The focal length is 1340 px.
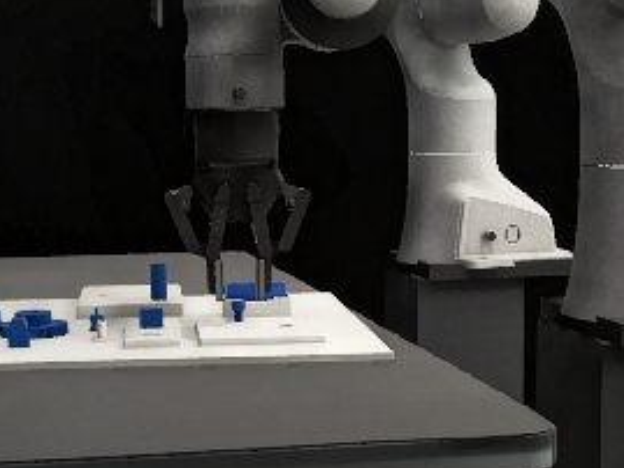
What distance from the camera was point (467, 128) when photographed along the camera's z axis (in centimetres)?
169.4

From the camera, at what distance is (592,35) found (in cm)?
125.1

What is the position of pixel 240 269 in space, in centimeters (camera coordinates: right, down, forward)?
(-9.6, 4.8, 177.9)

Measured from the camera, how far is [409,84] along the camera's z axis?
172.9 cm

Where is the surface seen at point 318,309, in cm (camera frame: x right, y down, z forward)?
(0.7, 7.7, 136.5)

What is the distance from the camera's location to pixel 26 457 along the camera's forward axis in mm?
797

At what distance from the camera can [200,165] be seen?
1.206 m

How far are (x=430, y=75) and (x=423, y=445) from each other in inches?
36.77

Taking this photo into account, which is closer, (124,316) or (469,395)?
(469,395)

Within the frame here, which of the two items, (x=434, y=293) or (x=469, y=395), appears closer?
(x=469, y=395)

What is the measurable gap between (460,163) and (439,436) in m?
0.882

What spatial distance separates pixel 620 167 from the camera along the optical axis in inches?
48.06

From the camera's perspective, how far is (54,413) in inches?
36.08

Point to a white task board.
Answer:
(189,332)

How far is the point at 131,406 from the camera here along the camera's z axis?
3.077 ft

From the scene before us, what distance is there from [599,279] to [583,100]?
0.543 feet

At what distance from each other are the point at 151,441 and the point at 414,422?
0.174 meters
